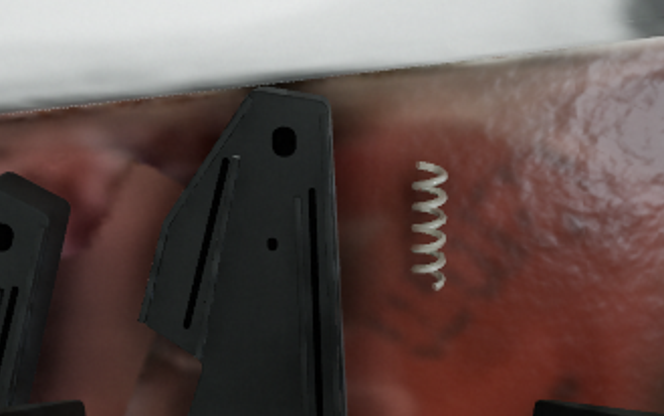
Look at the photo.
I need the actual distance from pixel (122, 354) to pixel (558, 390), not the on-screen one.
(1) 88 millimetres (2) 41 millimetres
(1) 88 millimetres
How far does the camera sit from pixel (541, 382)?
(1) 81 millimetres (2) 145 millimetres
(2) 145 millimetres
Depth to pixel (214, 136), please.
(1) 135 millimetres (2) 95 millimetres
(1) 135 millimetres
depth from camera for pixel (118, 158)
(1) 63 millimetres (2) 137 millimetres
(2) 137 millimetres
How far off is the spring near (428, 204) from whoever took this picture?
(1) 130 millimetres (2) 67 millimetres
(1) 130 millimetres
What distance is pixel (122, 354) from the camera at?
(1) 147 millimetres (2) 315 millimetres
(1) 147 millimetres
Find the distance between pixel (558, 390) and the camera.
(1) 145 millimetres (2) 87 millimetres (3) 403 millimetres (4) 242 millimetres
(1) 145 millimetres
